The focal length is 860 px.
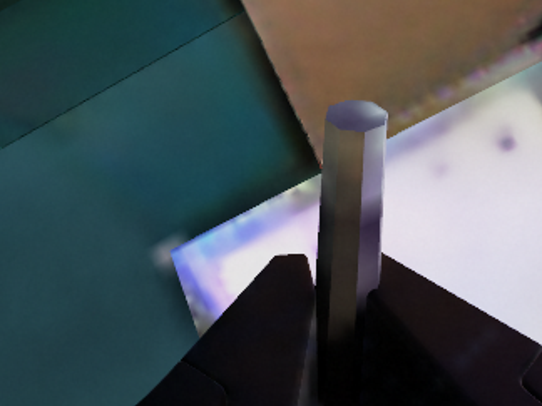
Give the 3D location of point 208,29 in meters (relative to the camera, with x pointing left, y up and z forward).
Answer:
(0.019, 0.054, 0.265)

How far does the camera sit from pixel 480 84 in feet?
0.858

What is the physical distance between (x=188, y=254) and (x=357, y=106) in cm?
16.6

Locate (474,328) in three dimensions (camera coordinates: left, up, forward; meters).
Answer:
(-0.018, -0.011, 0.079)

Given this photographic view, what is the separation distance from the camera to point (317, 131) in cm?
25.6

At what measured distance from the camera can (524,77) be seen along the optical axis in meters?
0.258

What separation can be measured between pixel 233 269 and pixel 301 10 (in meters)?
0.083

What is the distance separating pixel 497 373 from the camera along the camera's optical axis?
7.0cm

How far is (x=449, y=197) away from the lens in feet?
0.821

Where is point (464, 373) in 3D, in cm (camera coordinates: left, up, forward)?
(-1.5, -1.4, 7.0)

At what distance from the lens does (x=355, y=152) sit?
8.0 cm

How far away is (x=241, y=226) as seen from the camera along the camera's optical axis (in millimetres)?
246

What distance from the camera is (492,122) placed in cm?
25.5

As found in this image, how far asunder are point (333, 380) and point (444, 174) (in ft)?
0.531

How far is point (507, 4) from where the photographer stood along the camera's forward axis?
0.874 feet

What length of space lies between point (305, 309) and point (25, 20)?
204 mm
